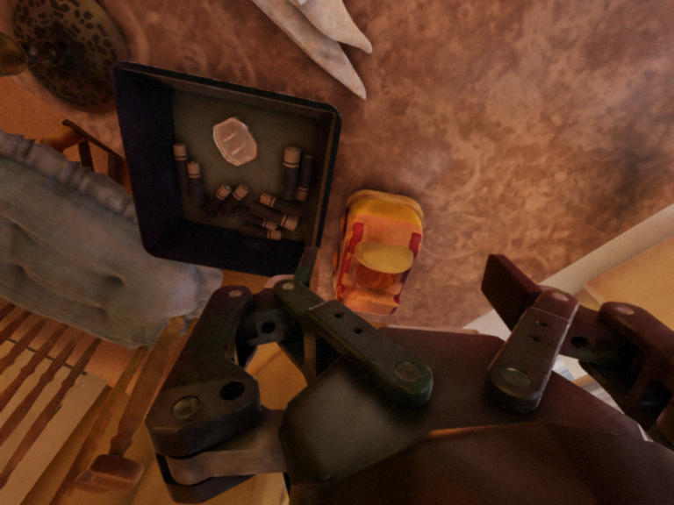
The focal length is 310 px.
The camera depth at the orange toy car at 365,245 is 28.6 centimeters.
The range from the camera to the rocking chair at 96,478 is 43.4 centimeters.
The z-distance from the camera to the battery at 224,206 is 31.9 centimeters.
The white crumpled cloth at 305,22 has a depth from the camera of 22.3 centimeters.
Looking through the camera, the pale octagonal plate at 234,140 is about 29.1 centimeters away.
